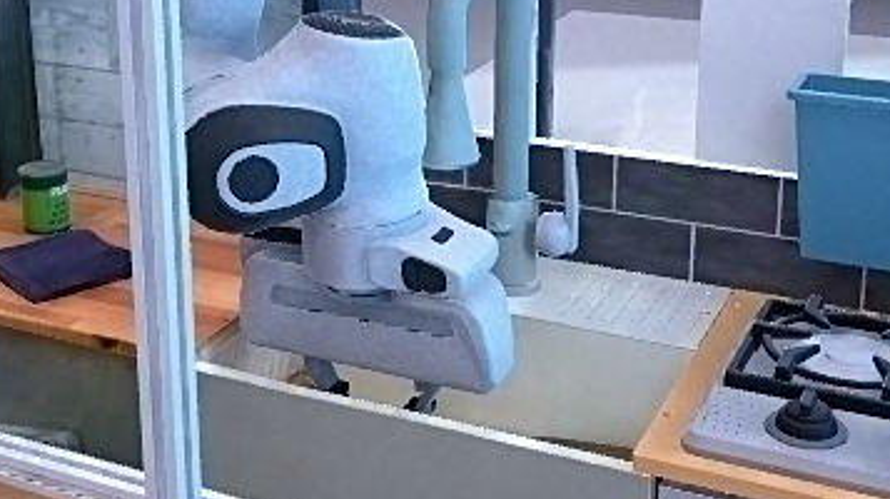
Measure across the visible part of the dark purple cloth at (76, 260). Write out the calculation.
Real size ≈ 10.4 cm
Endpoints: (0, 280), (124, 249)
Size in the image = √((124 − 0)² + (280 − 249)²) = 128 px
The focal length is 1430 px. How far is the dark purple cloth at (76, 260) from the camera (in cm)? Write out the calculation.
Distance = focal length × real size / size in the image = 1430 × 10.4 / 128 = 116.2 cm
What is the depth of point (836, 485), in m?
0.828
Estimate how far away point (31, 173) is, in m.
1.236
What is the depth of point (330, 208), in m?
0.936
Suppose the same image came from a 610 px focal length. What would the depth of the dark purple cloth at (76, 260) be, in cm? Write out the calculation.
Distance = focal length × real size / size in the image = 610 × 10.4 / 128 = 49.6 cm
